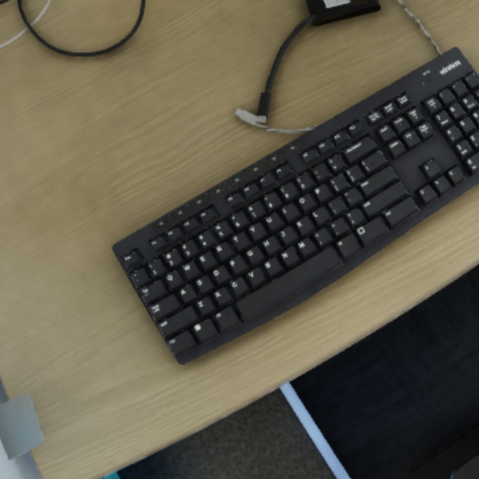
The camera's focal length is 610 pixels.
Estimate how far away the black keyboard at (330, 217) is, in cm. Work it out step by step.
True size: about 14.4 cm
Edge pixels: (287, 143), (359, 266)
Size in pixels = sqrt((359 - 287)^2 + (266 - 143)^2) = 143 px
Distance = focal length * true size / size in pixels = 610 * 14.4 / 143 = 61.4 cm
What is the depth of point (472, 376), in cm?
120.1
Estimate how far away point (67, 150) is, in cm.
70.0
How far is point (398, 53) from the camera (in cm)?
69.3
